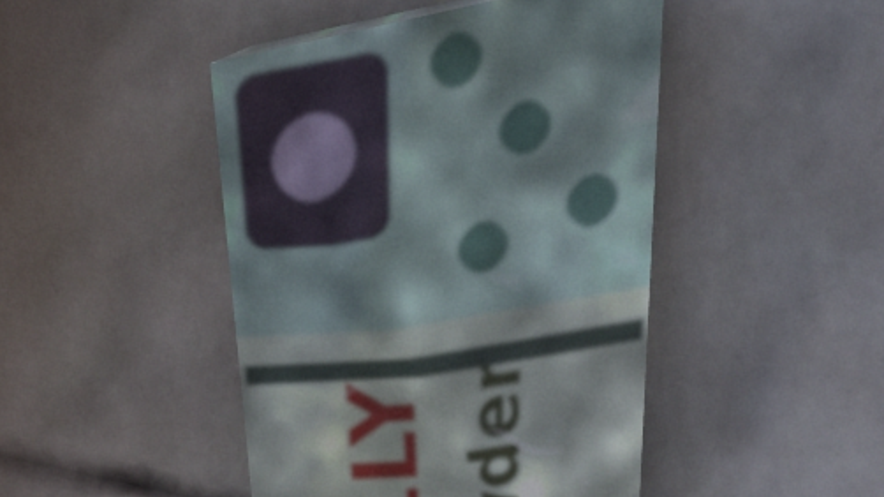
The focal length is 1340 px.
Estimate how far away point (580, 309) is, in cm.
20.1
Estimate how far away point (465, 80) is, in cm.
19.2
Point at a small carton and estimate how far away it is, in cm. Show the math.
Location: (518, 164)
Edge pixels: (235, 325), (647, 325)
Apparent span = 647 - 235 = 412 px
Real span: about 6.2 cm
Depth = focal length * real span / apparent span = 1340 * 6.2 / 412 = 20.2 cm
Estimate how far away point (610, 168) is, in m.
0.195
